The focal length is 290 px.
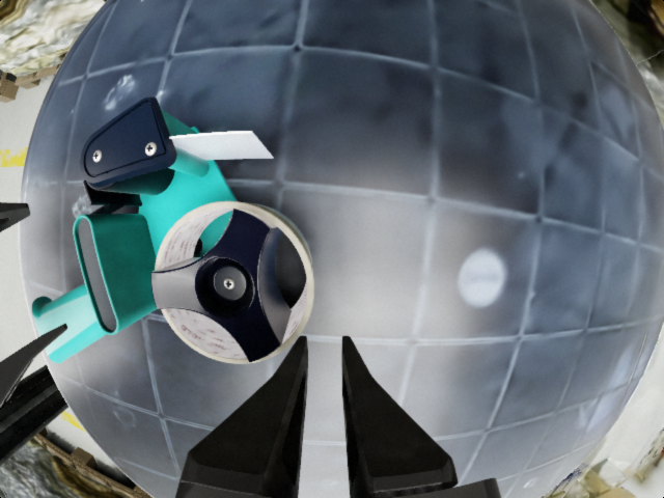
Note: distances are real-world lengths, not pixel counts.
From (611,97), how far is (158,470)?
2.175 ft

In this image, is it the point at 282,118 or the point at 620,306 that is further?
the point at 620,306

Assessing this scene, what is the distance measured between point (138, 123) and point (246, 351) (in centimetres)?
12.5

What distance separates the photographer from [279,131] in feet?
0.574

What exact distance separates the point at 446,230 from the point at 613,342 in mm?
293

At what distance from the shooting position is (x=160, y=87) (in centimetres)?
16.6

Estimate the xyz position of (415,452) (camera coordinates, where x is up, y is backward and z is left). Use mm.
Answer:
(-45, -51, -19)

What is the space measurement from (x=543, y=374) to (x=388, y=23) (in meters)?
0.340

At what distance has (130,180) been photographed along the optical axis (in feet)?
0.411

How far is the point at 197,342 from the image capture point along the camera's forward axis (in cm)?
13.8

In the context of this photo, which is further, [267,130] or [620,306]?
[620,306]

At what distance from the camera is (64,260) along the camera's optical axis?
177 millimetres

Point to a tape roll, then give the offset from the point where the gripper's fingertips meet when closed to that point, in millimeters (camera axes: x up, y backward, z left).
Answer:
[183,232], offset (51, -18, 77)

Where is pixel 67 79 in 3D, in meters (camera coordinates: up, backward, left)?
(0.167, -0.158, 0.260)

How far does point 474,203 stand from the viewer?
18.6cm

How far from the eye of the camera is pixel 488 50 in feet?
0.565

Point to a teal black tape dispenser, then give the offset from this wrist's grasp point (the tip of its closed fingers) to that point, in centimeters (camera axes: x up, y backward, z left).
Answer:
(257, 324), offset (0.6, -1.0, 3.3)

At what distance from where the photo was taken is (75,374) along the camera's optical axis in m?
0.190

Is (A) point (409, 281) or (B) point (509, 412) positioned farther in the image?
(B) point (509, 412)
